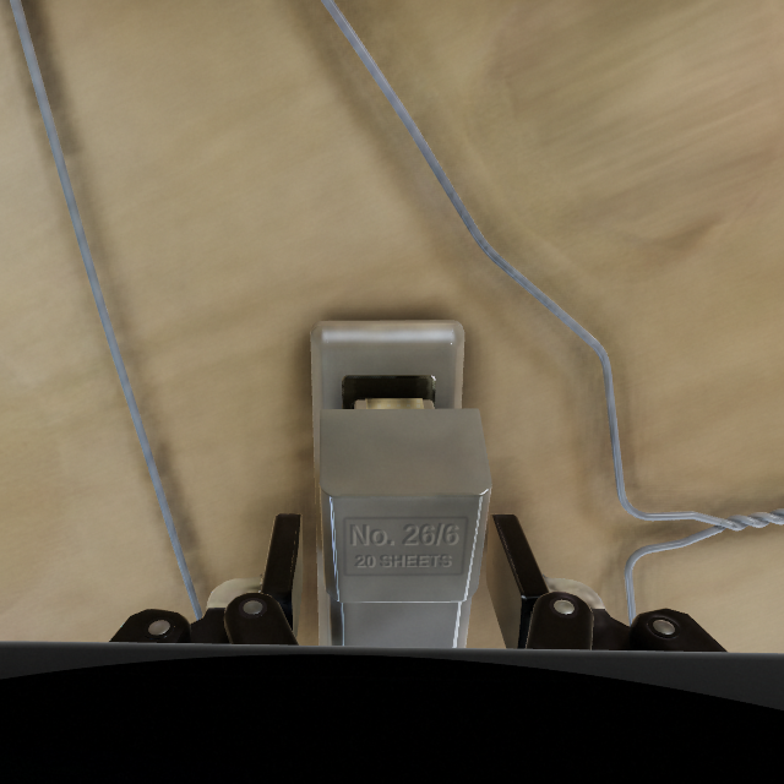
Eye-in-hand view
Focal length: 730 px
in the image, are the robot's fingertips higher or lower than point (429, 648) Higher
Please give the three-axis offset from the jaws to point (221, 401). Left: 4.6 centimeters; up: 3.6 centimeters; forward: 0.8 centimeters
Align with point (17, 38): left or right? Left
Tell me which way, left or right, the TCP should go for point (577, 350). Right
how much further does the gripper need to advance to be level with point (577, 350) 1.0 centimeters
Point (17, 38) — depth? 16.6 centimeters
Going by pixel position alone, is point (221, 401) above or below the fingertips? Above
